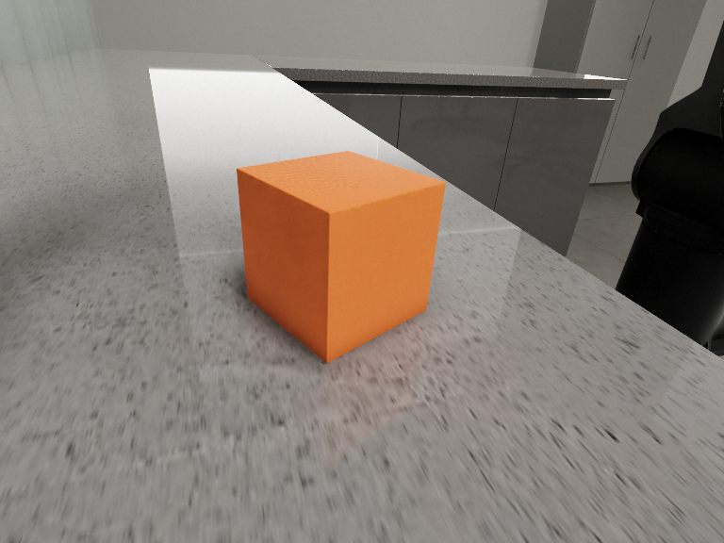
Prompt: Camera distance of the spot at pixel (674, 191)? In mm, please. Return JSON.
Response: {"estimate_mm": 299}

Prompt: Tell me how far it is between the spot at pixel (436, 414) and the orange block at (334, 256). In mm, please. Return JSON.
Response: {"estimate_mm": 62}

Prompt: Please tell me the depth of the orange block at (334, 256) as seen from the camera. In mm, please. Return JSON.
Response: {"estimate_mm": 141}

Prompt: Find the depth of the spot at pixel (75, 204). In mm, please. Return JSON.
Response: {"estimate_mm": 285}

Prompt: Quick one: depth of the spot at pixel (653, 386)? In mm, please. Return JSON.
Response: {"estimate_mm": 160}

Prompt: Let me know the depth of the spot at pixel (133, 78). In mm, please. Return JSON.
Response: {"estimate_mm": 910}

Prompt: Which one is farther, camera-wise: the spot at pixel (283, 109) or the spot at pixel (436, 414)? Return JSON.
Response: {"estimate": "spot at pixel (283, 109)"}

